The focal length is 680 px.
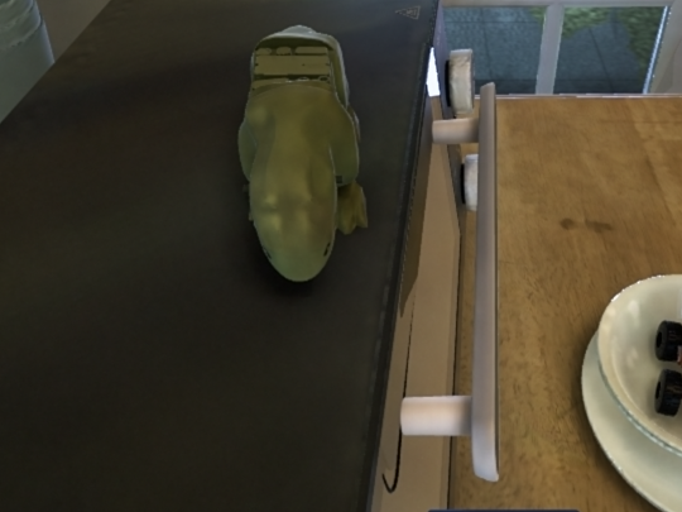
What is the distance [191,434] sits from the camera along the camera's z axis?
0.23 meters

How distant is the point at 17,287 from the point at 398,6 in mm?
258

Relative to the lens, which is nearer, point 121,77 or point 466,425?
point 466,425

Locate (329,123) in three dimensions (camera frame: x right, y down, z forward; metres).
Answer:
(-0.004, -0.049, 0.248)

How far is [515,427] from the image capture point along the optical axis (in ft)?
1.42

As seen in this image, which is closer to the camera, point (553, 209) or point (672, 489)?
point (672, 489)

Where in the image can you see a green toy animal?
(287, 143)

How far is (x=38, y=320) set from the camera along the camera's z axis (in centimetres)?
26.3

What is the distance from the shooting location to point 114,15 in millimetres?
418

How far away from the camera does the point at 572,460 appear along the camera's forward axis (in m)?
0.41

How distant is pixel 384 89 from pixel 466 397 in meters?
0.18

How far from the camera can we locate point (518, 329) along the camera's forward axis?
48.4 centimetres

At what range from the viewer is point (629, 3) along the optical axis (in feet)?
5.16

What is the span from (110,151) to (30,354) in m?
0.11

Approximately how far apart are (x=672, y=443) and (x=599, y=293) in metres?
0.15

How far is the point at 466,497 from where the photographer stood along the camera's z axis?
409mm

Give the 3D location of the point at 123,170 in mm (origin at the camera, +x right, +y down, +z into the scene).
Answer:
(-96, -39, 318)

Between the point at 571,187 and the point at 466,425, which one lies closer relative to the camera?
the point at 466,425
